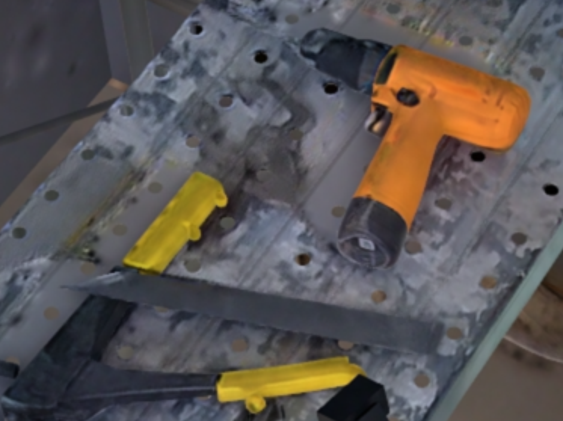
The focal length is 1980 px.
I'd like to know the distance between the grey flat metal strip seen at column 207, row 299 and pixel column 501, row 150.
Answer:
0.27 m
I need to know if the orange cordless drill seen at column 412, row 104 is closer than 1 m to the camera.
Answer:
no
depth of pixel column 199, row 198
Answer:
1.59 m
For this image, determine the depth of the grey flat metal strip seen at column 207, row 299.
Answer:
1.53 m
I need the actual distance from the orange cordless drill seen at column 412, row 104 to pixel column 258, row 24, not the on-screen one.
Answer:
0.17 m
